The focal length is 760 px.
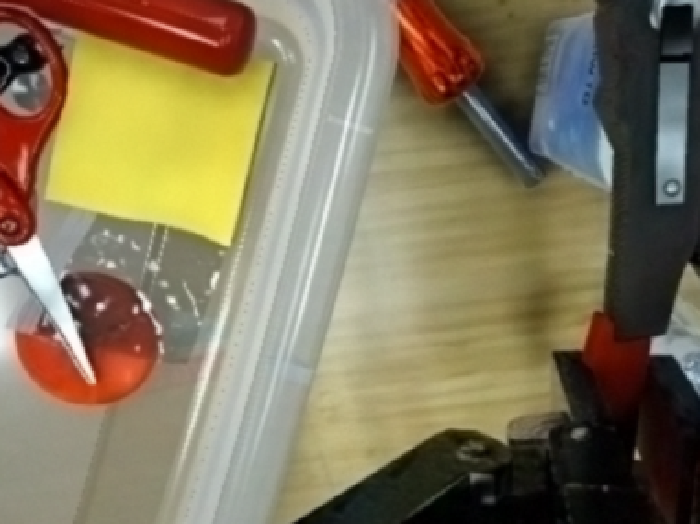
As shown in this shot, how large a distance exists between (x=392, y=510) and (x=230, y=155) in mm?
229

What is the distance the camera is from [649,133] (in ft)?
0.455

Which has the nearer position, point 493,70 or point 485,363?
point 493,70

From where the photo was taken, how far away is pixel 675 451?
132mm

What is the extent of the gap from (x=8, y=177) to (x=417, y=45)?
0.171m

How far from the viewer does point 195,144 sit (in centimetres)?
31.4

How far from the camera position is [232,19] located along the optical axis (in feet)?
0.916

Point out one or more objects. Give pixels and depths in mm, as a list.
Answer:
- red nut driver (125,2): 281 mm

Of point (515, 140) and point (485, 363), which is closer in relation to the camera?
point (515, 140)

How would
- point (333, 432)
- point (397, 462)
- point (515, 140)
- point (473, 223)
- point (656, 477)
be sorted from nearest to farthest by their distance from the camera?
point (397, 462)
point (656, 477)
point (515, 140)
point (473, 223)
point (333, 432)

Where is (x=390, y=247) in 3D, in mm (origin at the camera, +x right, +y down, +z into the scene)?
(19, -7, 336)

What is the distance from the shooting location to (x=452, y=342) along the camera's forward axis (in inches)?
13.57

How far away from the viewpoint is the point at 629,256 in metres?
0.145

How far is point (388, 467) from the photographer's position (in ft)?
0.378

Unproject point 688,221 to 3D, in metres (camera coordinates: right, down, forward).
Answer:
(0.066, -0.008, 0.143)

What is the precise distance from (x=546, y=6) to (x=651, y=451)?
21.5 cm

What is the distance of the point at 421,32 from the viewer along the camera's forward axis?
0.287 m

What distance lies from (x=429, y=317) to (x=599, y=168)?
5.77 inches
